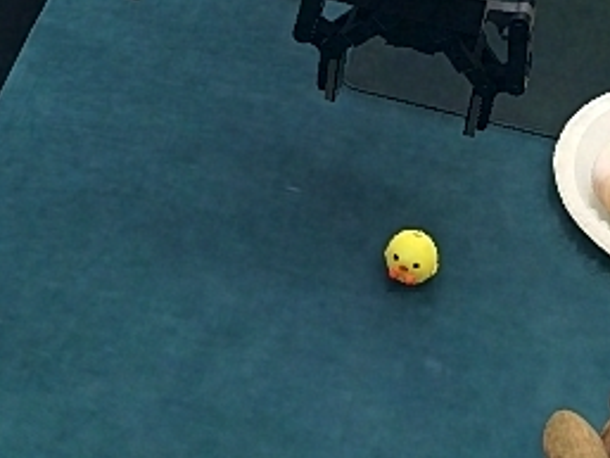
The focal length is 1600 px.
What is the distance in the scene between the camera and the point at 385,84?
1.219m

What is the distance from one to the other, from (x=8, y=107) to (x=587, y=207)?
0.425 meters

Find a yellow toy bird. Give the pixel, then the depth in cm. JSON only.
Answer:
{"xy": [411, 255], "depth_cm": 106.2}

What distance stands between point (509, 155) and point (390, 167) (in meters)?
0.090

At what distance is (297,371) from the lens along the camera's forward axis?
102.7 centimetres

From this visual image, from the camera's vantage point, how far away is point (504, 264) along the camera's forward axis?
1.104 meters

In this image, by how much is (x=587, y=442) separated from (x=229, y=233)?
1.102 ft

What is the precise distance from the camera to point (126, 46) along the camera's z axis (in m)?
1.231

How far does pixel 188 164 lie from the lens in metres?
1.147

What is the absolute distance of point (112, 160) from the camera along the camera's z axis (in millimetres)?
1145

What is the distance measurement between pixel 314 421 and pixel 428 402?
0.075 m

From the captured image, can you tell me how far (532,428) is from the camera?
101.0cm

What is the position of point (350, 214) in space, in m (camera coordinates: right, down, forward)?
(0.032, -0.010, 1.125)

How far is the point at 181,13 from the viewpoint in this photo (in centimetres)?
126.4

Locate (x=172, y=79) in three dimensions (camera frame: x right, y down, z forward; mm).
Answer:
(-100, -113, 1209)
